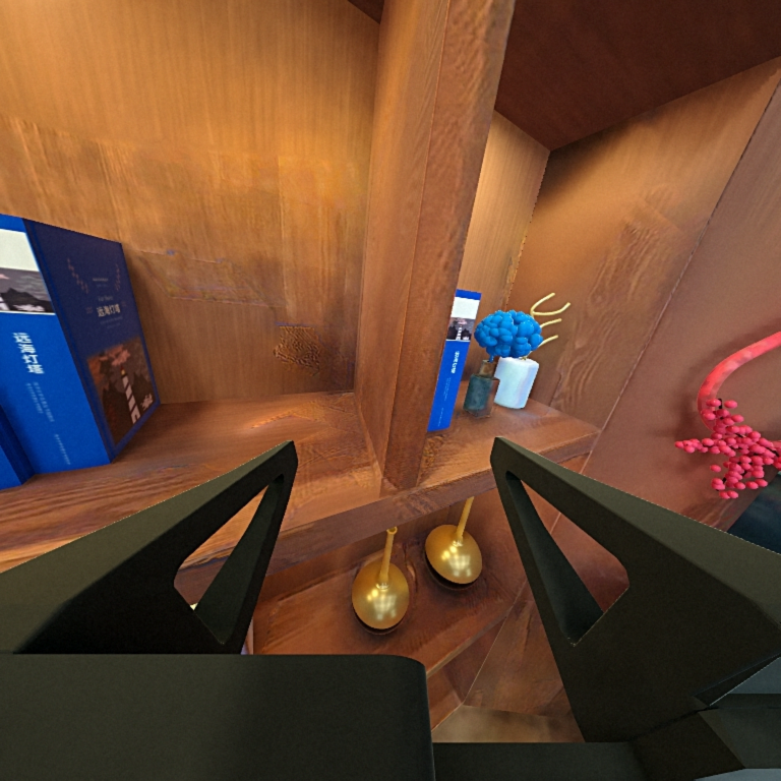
the surface at (124, 273) or the surface at (10, 326) closer to end-of-arm tool ... The surface at (10, 326)
fingertip approach offset of the dark vase located at (477, 387) ... 30.9 centimetres
claw tip to the artificial blue flower located at (515, 341) distance ... 33.3 centimetres
the dark vase located at (477, 387) left/right of gripper ... Right
left/right shift for the surface at (139, 481) ... Left by 24.1 centimetres
wrist image vertical delta from the tool axis to the surface at (139, 481) ... Down by 10.9 centimetres
forward gap from the fingertips along the tool axis to the surface at (139, 481) ... 7.8 centimetres
